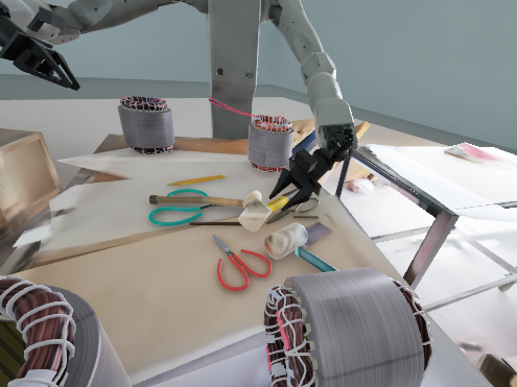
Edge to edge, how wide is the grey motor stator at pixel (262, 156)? 13.7 cm
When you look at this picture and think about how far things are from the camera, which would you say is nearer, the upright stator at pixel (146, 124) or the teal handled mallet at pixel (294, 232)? the teal handled mallet
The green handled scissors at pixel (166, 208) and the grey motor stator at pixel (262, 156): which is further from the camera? the grey motor stator
